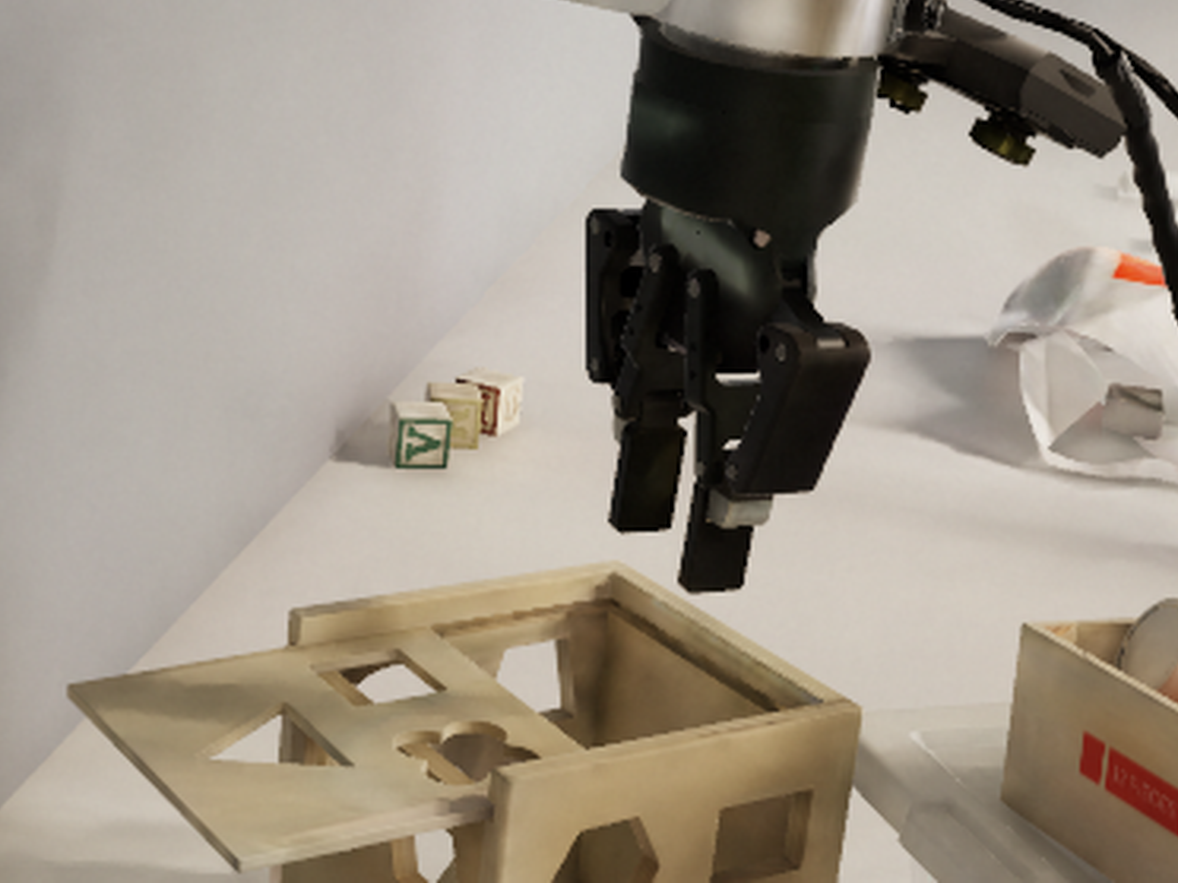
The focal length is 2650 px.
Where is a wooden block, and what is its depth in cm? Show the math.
Pixel: (410, 422)
Opposite edges: (419, 401), (419, 468)
Size in the image = 468 - 401 = 67 px
Physical size ≈ 3.7 cm
Depth = focal length * physical size / size in the image = 2650 * 3.7 / 67 = 146.3 cm
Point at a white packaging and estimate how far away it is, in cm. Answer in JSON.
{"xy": [1132, 305], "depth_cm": 162.2}
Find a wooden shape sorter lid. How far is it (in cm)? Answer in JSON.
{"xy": [305, 805], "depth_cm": 79.4}
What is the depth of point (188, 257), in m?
1.168
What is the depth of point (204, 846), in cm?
103.2
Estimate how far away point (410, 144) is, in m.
1.540
